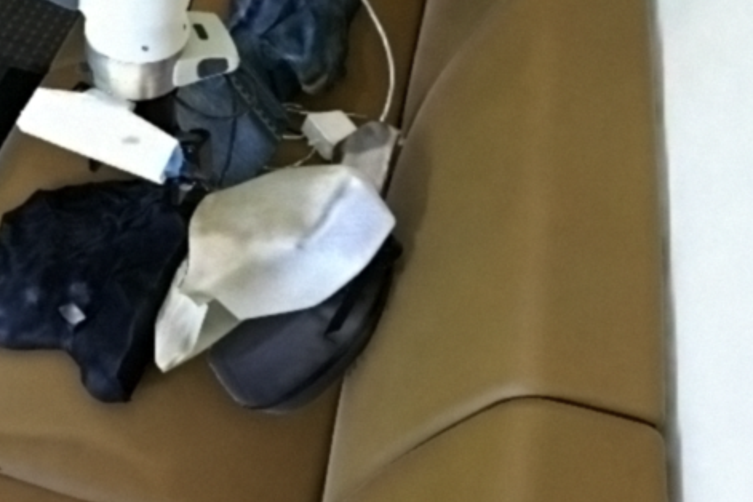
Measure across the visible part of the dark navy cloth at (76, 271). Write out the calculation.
Actual size ~ 22.7 cm
Endpoints: (40, 350), (119, 180)
Apparent size = sqrt((119 - 40)**2 + (350 - 180)**2) = 187 px
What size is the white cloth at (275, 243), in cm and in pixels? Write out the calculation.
Actual size ~ 25.2 cm
Endpoints: (167, 291), (380, 197)
Apparent size = sqrt((380 - 167)**2 + (291 - 197)**2) = 233 px
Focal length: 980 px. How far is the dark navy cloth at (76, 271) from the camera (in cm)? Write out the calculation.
Depth = focal length * actual size / apparent size = 980 * 22.7 / 187 = 119.0 cm
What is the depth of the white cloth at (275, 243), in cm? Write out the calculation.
Depth = focal length * actual size / apparent size = 980 * 25.2 / 233 = 106.0 cm
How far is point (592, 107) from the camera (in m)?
1.027
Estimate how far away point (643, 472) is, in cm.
76.0
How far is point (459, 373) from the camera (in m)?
0.856
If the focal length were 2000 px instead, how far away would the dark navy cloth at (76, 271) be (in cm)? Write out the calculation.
Depth = focal length * actual size / apparent size = 2000 * 22.7 / 187 = 242.8 cm
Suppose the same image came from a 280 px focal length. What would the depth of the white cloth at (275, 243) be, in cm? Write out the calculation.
Depth = focal length * actual size / apparent size = 280 * 25.2 / 233 = 30.3 cm
